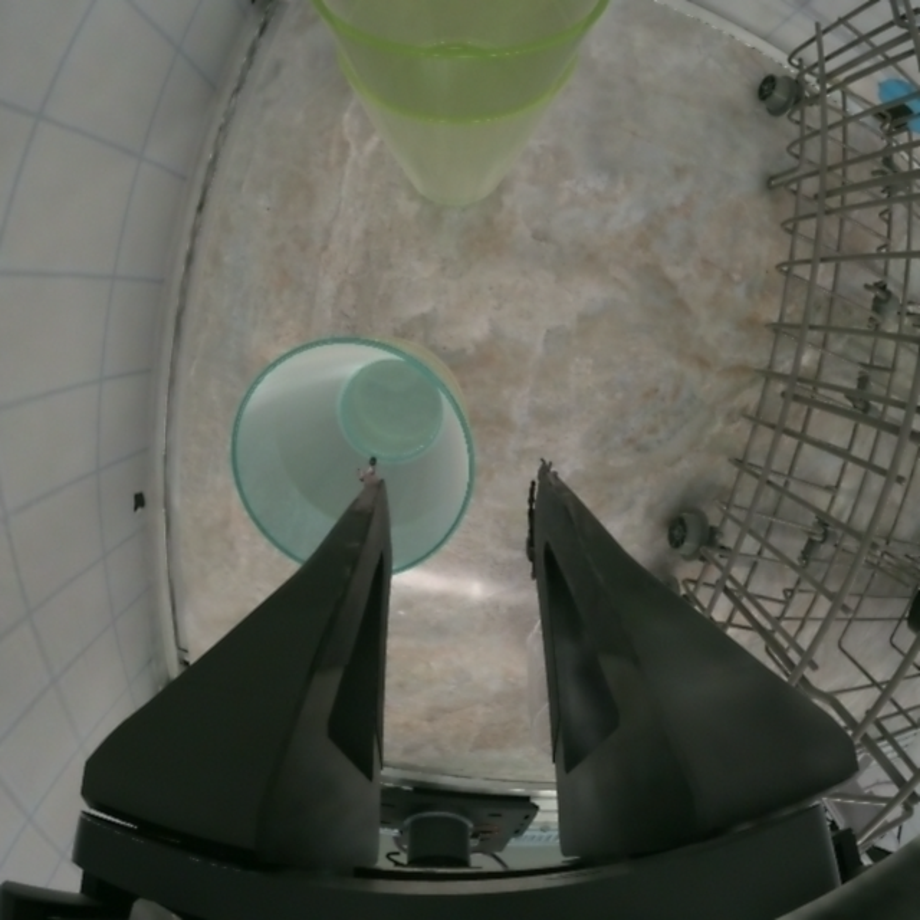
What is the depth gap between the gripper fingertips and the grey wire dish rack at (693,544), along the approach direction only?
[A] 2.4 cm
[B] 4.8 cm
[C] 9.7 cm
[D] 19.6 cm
[C] 9.7 cm
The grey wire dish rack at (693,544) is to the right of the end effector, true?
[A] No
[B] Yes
[B] Yes
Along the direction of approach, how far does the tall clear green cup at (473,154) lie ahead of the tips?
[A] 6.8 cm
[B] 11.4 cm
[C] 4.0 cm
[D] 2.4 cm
[B] 11.4 cm
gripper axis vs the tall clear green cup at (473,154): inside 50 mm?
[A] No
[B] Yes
[A] No
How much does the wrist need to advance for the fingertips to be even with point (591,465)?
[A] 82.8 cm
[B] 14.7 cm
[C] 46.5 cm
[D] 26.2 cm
[B] 14.7 cm
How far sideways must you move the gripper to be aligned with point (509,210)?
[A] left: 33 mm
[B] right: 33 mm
[B] right: 33 mm
